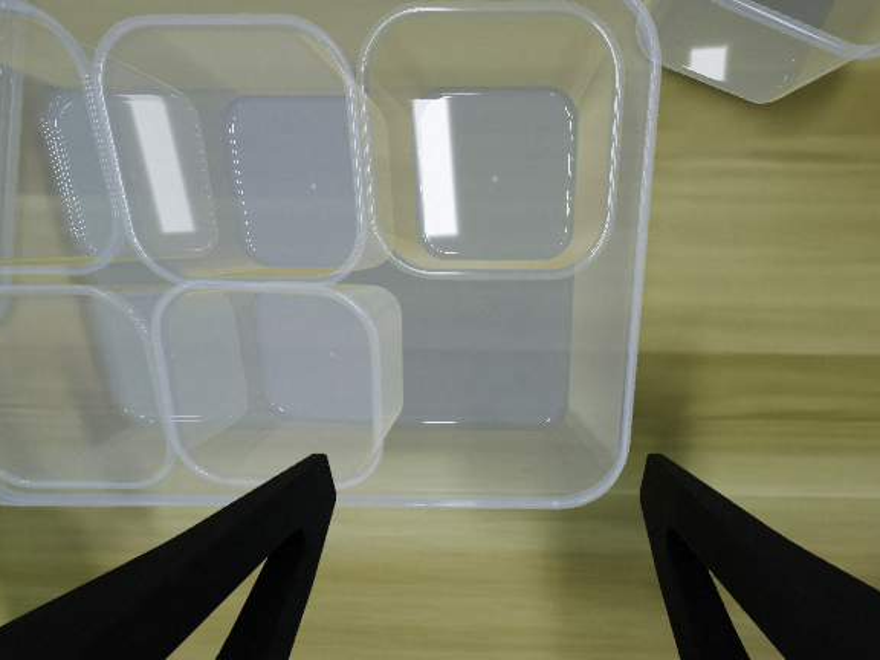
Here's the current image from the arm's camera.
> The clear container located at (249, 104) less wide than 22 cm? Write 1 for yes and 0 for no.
1
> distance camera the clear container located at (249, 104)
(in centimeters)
About 18.5 cm.
